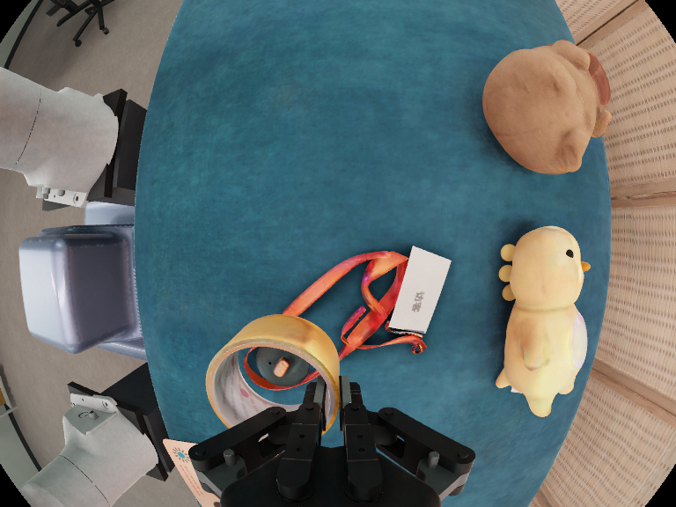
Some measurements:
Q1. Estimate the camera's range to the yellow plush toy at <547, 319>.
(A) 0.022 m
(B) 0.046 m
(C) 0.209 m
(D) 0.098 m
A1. C

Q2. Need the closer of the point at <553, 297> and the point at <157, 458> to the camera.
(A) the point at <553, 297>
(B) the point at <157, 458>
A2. A

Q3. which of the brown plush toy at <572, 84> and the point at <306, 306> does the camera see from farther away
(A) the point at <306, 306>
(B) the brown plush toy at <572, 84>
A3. A

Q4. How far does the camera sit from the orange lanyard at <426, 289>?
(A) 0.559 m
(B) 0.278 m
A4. B

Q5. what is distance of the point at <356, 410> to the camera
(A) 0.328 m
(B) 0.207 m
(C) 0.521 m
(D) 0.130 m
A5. D

